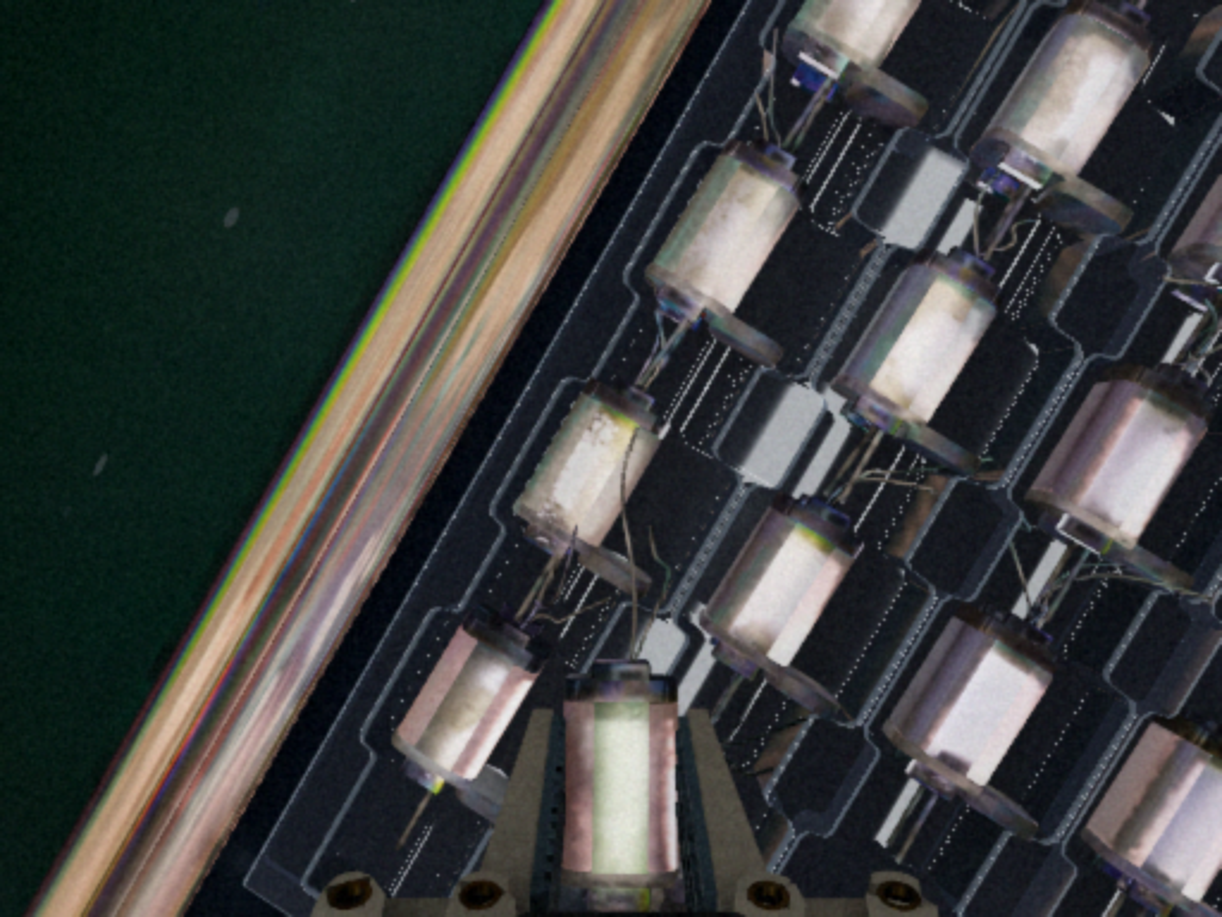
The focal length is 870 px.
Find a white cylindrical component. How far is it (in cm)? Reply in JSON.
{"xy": [628, 791], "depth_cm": 17.8}
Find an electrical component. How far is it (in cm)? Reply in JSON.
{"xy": [562, 474], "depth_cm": 22.5}
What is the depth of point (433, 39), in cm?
25.9
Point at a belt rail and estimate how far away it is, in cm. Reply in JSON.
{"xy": [428, 330], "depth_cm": 25.4}
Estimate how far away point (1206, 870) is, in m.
0.213
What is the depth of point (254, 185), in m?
0.263
